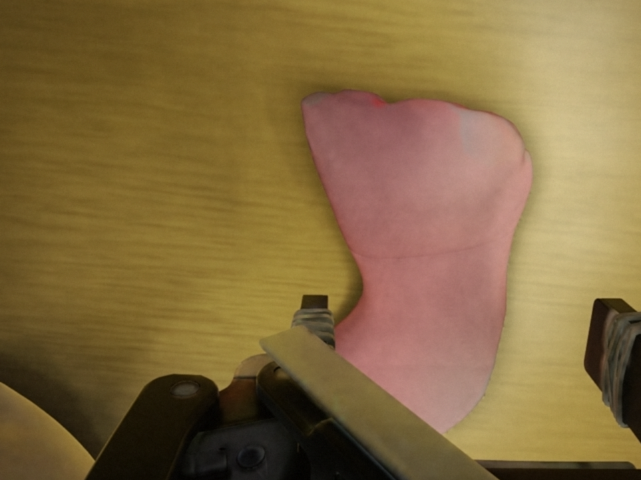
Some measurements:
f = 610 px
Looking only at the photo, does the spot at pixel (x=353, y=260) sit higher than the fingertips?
yep
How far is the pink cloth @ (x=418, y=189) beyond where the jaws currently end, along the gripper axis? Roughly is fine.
4 centimetres
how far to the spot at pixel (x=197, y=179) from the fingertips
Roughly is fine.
11 centimetres
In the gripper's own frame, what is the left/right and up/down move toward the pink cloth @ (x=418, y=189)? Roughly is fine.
left: 1 centimetre / up: 3 centimetres
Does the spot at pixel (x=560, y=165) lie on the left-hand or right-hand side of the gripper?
right
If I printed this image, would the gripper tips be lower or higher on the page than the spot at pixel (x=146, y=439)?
higher
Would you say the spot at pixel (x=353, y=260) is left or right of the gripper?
left
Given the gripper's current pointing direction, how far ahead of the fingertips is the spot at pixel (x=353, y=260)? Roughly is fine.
7 centimetres
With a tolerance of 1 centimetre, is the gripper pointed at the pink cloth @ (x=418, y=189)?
nope
